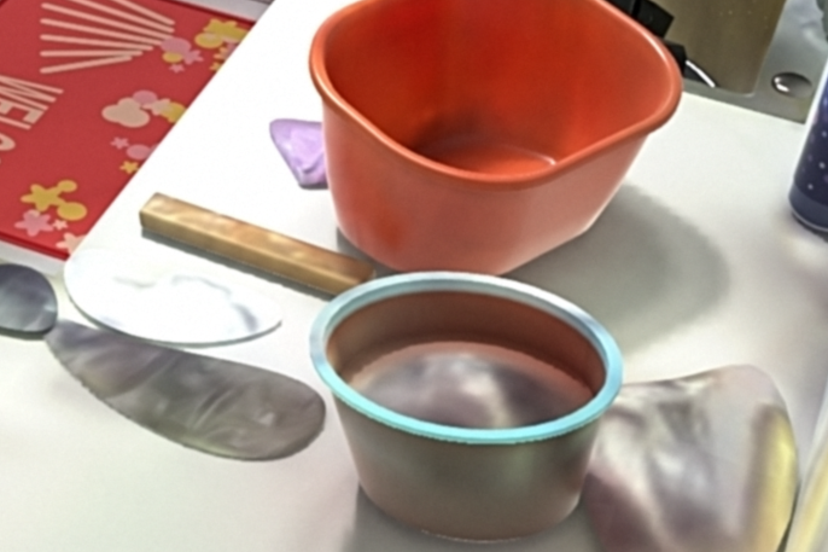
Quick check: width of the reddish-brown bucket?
0.19 m wide.
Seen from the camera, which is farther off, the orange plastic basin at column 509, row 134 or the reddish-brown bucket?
I think the orange plastic basin.
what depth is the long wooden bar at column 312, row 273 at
Its depth is about 1.29 m.
